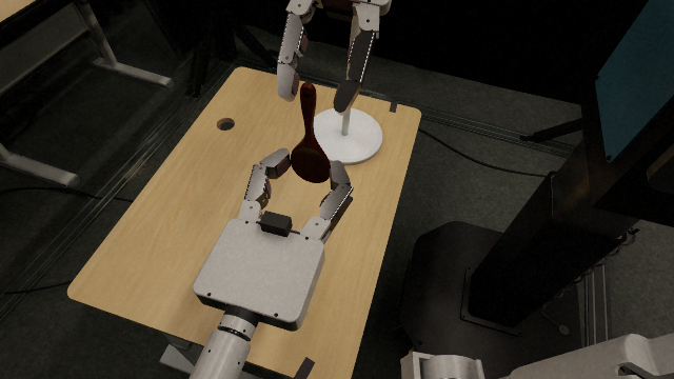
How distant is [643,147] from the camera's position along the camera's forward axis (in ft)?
1.657

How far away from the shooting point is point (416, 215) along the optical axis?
169.2 cm

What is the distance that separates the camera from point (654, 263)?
1602mm

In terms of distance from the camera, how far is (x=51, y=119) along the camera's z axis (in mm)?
1934

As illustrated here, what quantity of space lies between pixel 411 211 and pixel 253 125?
861 millimetres

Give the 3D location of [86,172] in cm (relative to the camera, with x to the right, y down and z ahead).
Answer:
(-110.7, -7.7, 175.3)

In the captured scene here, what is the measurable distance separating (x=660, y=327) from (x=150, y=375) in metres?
1.795

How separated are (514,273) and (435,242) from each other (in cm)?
40.6

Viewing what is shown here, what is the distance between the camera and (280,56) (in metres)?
0.607

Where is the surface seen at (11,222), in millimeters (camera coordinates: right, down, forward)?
(-1306, 133, 1587)

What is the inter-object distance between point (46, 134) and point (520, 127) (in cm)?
232.8

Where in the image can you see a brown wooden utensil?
(311, 161)

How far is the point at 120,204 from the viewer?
5.446 feet

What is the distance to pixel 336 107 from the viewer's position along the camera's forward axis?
1.977ft

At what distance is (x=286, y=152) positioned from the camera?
688mm

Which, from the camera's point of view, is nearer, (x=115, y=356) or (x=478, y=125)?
(x=115, y=356)

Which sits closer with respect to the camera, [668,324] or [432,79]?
[668,324]
